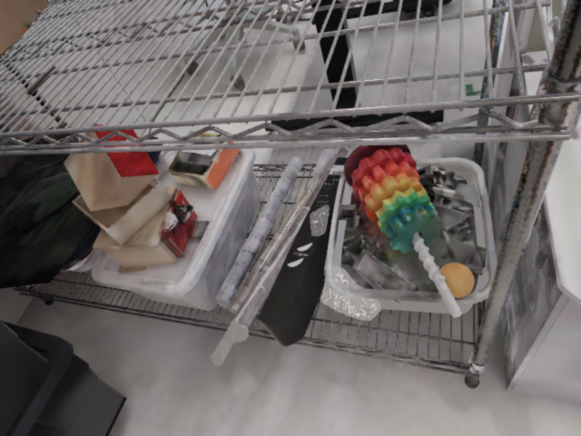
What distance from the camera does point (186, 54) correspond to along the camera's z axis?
0.483 metres

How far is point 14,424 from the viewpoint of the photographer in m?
0.650

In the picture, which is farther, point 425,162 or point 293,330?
point 425,162

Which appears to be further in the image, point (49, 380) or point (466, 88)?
point (466, 88)

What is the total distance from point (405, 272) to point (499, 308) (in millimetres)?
238

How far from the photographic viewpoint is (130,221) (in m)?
0.754

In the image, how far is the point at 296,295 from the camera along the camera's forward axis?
752 mm

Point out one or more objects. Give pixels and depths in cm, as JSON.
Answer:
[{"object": "packaging", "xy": [320, 214], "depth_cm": 83.1}, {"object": "marbled roll", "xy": [249, 258], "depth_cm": 92.7}, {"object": "round disc", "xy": [457, 275], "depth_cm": 62.8}]

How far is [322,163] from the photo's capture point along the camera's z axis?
108.9 centimetres

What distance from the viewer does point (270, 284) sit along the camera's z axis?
87.2 centimetres

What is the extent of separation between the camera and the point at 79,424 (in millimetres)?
817

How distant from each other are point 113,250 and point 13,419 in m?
0.335

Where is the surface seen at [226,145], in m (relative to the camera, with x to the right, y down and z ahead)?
(-0.063, -0.071, 0.367)

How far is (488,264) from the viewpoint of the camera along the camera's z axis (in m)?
0.666

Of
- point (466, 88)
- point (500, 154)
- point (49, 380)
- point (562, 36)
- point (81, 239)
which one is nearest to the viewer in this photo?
point (562, 36)

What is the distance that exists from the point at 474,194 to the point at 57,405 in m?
0.953

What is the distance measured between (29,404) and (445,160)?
0.952m

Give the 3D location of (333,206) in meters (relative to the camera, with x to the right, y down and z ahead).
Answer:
(0.100, -0.026, 0.870)
